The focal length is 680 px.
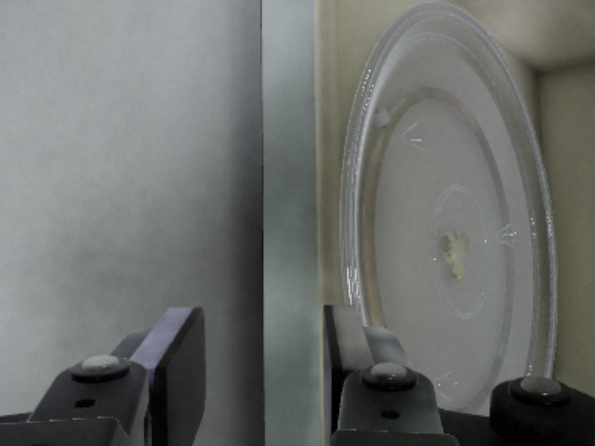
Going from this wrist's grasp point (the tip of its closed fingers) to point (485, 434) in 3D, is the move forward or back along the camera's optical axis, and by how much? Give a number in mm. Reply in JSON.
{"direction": "back", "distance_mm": 49}

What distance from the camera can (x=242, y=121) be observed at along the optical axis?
0.302 m

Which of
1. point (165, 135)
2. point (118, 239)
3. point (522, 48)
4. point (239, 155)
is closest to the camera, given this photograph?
point (118, 239)

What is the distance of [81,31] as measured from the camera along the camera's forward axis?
9.38 inches

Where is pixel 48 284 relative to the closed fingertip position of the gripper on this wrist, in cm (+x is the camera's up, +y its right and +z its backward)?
(0.7, -7.4, -8.4)

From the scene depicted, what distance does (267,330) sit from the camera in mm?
274

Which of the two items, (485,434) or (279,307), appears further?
(279,307)

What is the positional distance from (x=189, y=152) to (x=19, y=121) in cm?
7.4

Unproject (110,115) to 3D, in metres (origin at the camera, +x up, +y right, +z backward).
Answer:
(0.039, -0.067, -0.245)

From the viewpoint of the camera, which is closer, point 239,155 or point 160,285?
point 160,285

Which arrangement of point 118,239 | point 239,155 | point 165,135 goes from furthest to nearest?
point 239,155
point 165,135
point 118,239

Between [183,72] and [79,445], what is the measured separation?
0.232m

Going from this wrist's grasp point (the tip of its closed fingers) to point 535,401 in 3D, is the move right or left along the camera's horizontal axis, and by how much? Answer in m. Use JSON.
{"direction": "right", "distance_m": 0.035}

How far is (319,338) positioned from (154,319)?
62 mm

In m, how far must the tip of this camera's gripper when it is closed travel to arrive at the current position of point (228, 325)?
0.151

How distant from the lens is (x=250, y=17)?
0.312 meters

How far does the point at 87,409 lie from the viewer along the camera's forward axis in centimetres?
7.8

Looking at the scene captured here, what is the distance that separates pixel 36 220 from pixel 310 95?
0.374 feet

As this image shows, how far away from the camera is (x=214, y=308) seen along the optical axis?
27.9 cm

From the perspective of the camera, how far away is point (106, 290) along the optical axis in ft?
0.780

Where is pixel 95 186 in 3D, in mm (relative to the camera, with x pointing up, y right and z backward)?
(13, -70, -238)

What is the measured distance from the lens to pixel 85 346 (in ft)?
0.753

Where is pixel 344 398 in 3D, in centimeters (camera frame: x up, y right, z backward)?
(-2.2, 0.6, -8.4)

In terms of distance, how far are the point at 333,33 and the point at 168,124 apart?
8.1 cm

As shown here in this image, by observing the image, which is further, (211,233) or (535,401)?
(211,233)

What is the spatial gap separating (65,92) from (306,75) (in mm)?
93

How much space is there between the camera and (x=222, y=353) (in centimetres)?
28.1
